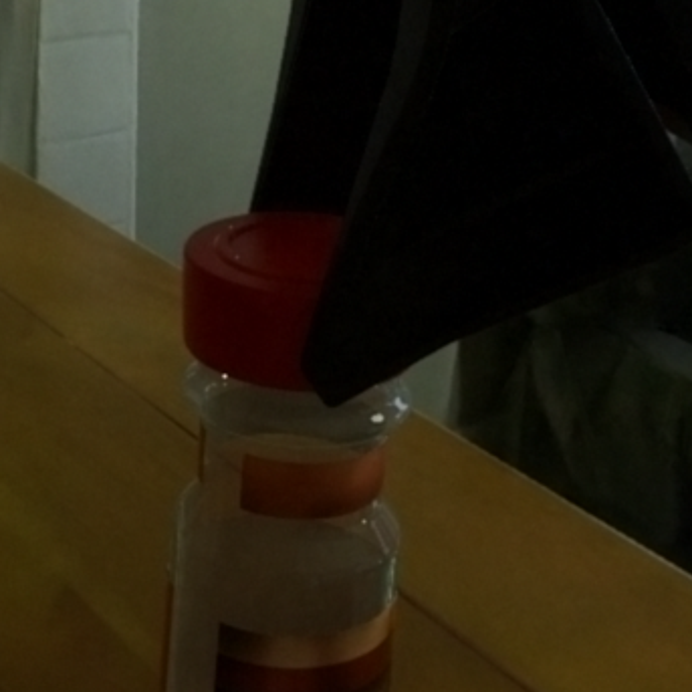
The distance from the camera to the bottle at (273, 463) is 28.3 cm.
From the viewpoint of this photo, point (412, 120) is 23.7 cm away.
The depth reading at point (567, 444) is 213.3 cm.
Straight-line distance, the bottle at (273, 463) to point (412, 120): 8.3 cm.
